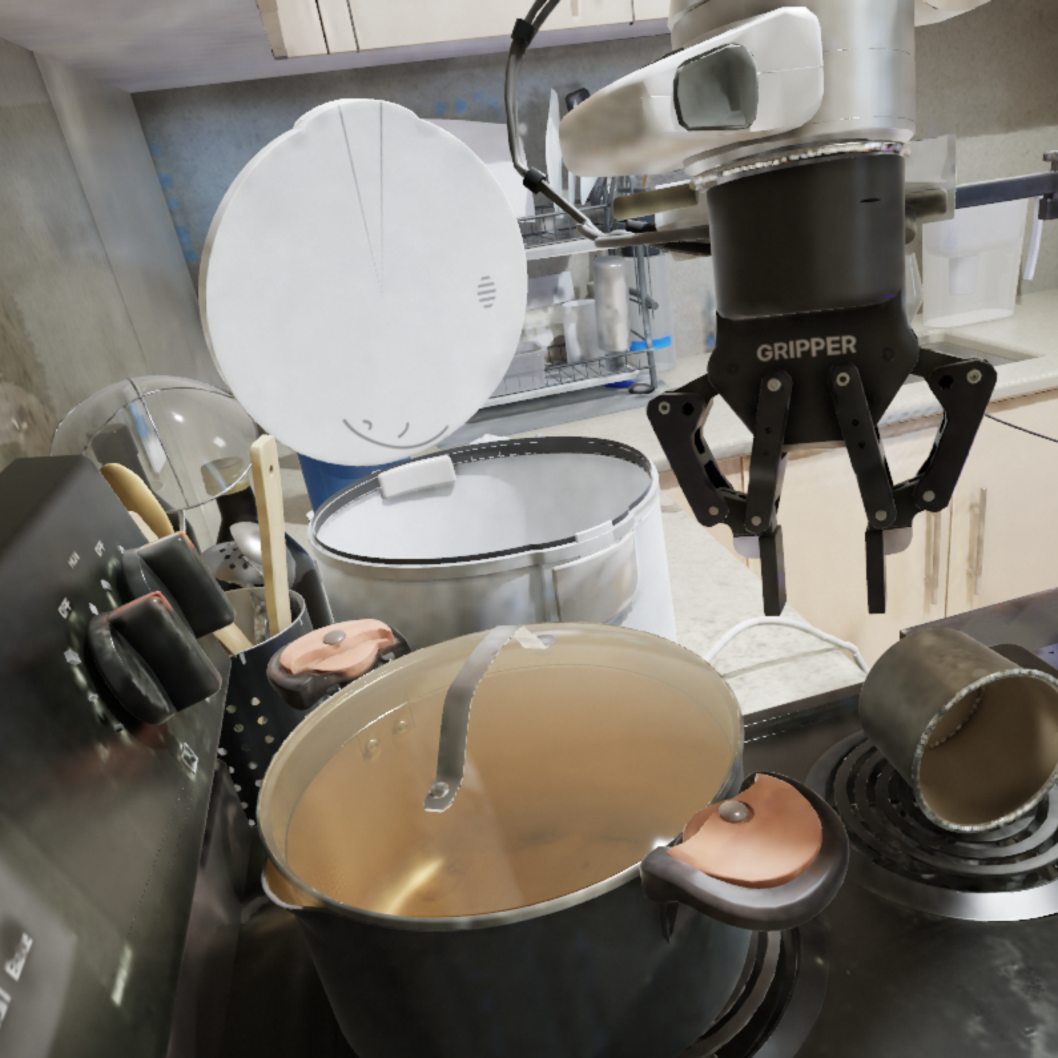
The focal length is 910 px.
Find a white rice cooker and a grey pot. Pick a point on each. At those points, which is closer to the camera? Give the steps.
White rice cooker: pixel (373, 229), depth ≈ 67.6 cm
Grey pot: pixel (586, 1013), depth ≈ 37.3 cm
Comparison: 37.3 < 67.6
Closer: grey pot
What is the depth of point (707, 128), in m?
0.292
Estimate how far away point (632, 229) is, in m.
0.436
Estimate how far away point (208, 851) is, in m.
0.498
